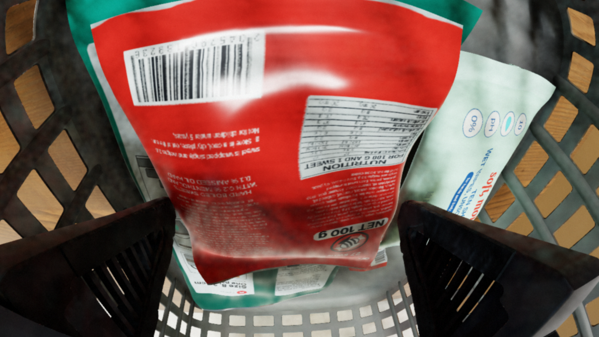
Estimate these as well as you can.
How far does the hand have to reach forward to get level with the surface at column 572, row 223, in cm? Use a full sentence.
For the fingertips to be even with the surface at column 572, row 223, the arm must advance 4.5 centimetres.
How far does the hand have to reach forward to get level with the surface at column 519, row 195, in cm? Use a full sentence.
For the fingertips to be even with the surface at column 519, row 195, the arm must advance 0.9 centimetres.
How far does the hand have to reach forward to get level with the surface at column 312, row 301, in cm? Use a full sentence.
For the fingertips to be even with the surface at column 312, row 301, the arm must advance 11.0 centimetres.
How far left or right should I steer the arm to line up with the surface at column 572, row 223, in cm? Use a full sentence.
The lateral offset of the surface at column 572, row 223 from the gripper fingertips is 34.8 centimetres right.
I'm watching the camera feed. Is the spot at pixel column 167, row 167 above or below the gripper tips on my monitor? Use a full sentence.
The spot at pixel column 167, row 167 appears above the gripper tips in the camera image.
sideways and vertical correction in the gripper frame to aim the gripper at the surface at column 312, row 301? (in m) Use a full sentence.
The alignment correction needed for the surface at column 312, row 301 in the gripper's own frame is 0.038 metres right and 0.223 metres down.
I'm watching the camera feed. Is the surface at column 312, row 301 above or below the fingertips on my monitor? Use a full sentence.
In the photo, the surface at column 312, row 301 is below the fingertips.
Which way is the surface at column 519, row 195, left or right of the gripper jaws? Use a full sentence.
Aligning the TCP with the surface at column 519, row 195 requires a shift to the right.
